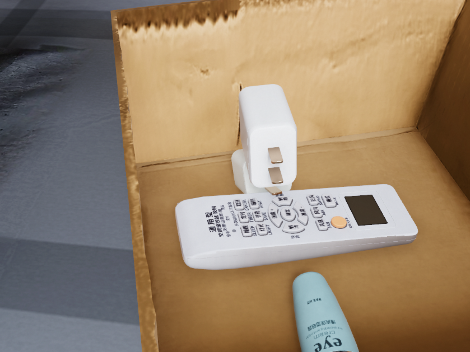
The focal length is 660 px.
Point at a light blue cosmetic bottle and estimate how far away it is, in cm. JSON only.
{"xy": [312, 306], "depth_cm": 31.9}
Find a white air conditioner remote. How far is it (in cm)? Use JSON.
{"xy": [274, 219], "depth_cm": 37.2}
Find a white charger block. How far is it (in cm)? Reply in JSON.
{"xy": [272, 140], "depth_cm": 34.8}
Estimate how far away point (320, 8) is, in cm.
40.0
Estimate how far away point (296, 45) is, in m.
0.414
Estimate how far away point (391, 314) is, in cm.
34.2
